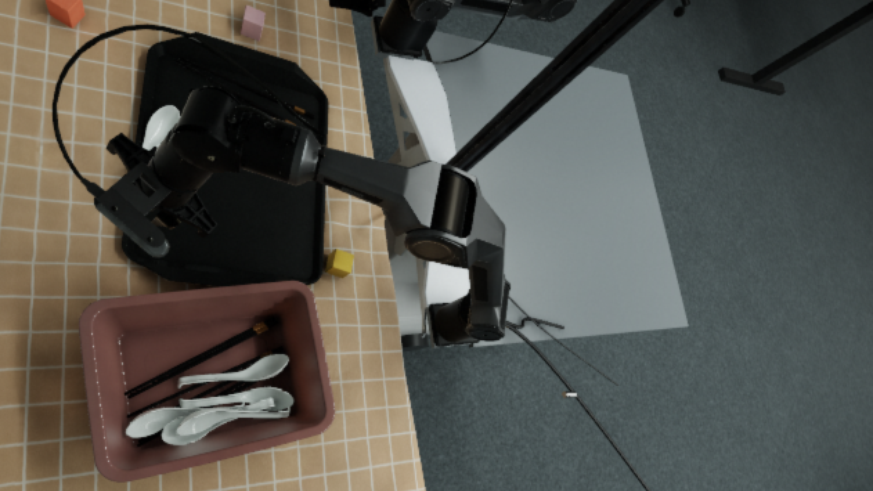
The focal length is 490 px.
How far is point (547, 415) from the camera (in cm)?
191.0
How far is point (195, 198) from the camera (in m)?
0.613
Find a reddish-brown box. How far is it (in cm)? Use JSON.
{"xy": [144, 331], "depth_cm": 70.1}
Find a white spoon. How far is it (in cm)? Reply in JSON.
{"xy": [264, 371], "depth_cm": 74.8}
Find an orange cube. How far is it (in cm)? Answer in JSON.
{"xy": [72, 6], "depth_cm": 72.5}
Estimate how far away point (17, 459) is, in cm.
61.5
